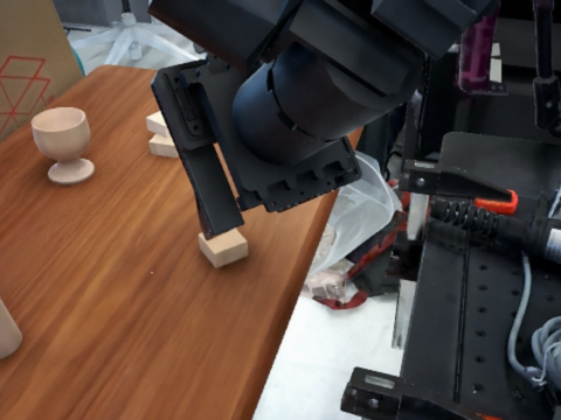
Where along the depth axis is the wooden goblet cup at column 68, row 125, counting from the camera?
61.0 cm
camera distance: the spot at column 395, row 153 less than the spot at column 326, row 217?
No
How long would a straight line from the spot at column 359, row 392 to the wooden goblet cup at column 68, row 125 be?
37.5 cm
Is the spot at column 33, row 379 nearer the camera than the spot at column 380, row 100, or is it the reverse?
The spot at column 380, row 100
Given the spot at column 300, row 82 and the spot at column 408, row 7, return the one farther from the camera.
The spot at column 300, row 82
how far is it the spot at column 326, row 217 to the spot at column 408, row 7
32.9 cm
